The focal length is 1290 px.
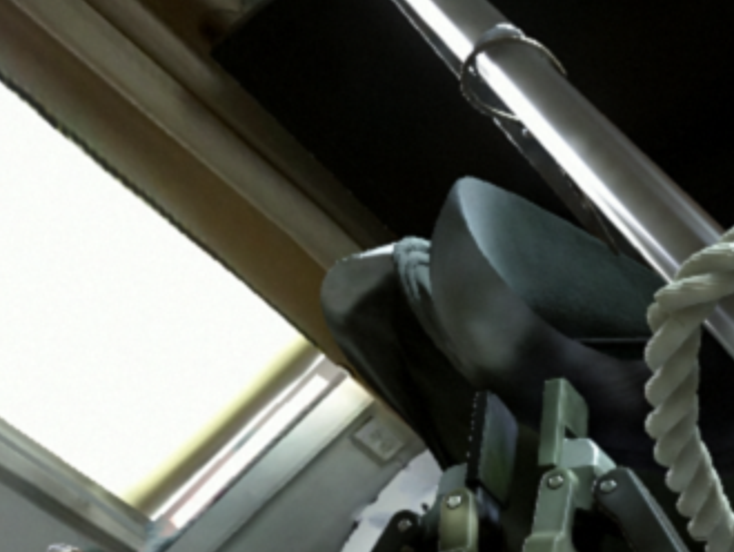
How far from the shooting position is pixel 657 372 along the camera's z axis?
11.77 inches

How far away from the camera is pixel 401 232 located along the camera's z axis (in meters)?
2.282

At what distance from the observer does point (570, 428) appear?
1.369 feet

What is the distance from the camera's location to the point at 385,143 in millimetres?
2172

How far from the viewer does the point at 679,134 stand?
83.47 inches

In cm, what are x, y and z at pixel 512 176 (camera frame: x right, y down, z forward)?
(24.7, -16.6, 220.3)

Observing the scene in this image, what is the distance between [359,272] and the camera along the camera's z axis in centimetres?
65.9

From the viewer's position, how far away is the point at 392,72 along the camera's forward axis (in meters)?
2.083

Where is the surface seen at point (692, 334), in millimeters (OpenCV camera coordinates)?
(75, 13, 293)

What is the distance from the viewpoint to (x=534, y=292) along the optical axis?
1.802ft

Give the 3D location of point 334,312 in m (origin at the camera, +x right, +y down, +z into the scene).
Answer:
(-0.017, 0.020, 0.693)

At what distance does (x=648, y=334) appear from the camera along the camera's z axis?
0.562m
